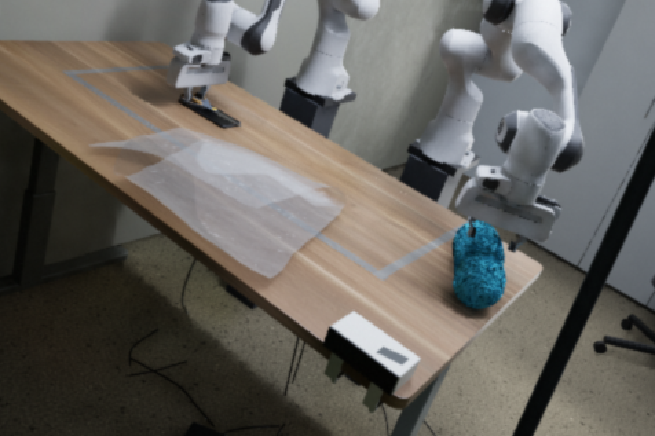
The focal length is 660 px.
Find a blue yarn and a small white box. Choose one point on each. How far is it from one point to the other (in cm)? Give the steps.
Blue yarn: at (476, 289), depth ~ 130.7 cm
Small white box: at (377, 350), depth ~ 106.0 cm
Offset across the image ~ 20.5 cm
Depth offset = 130.7 - 106.0 = 24.7 cm
Distance = sqrt(offset across the image**2 + depth offset**2) = sqrt(20.5**2 + 24.7**2) = 32.1 cm
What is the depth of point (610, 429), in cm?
254.9
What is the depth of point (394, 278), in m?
1.35
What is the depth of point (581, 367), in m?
2.87
